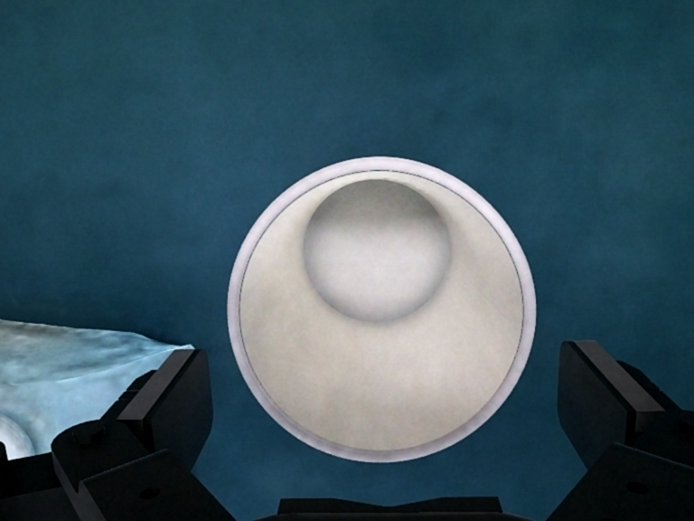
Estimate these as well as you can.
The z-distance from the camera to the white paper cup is 0.218 m.
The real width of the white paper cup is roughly 0.074 m.
